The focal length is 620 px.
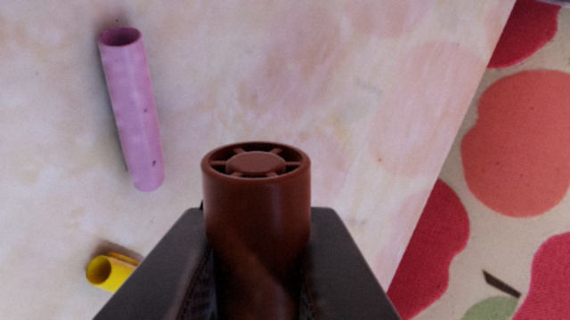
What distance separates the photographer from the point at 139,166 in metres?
0.209

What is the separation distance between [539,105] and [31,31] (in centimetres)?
67.9

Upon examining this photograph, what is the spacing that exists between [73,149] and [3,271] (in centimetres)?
4.2

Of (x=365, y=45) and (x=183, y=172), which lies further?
(x=365, y=45)

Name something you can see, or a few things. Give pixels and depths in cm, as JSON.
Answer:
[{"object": "pink pen cap", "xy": [130, 94], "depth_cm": 19.1}]

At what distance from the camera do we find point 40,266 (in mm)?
200

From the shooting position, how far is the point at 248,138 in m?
0.288

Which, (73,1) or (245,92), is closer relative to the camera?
(73,1)

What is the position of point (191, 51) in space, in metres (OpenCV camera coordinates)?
(-0.034, -0.040, 0.230)

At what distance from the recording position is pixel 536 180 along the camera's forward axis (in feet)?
2.320

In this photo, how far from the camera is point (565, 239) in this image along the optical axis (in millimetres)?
676

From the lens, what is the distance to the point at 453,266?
0.706 meters

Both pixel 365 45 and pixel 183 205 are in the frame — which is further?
pixel 365 45

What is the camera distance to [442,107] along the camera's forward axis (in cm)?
58.3

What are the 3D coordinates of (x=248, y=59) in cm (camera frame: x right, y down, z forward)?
(-1.5, -4.3, 26.5)

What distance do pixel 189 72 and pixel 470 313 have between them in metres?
0.547

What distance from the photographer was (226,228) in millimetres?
65

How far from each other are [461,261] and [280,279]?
2.208 feet
